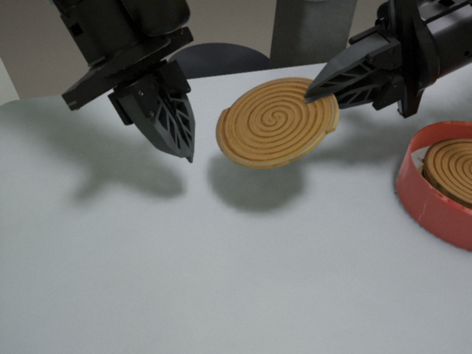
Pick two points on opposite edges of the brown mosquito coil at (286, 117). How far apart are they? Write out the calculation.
True span ≈ 12.0 cm
Edges: (221, 150), (333, 94)
Span in the image = √((333 − 221)² + (150 − 94)²) = 125 px
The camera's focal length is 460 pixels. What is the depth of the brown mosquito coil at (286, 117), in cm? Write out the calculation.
Distance from the camera = focal length × true span ÷ span in the image = 460 × 12.0 ÷ 125 = 44.2 cm
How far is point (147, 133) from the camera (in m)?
0.41
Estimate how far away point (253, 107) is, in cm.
46.3
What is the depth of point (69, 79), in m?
2.00
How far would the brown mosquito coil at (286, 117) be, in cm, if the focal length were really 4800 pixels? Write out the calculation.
Distance from the camera = focal length × true span ÷ span in the image = 4800 × 12.0 ÷ 125 = 460.8 cm
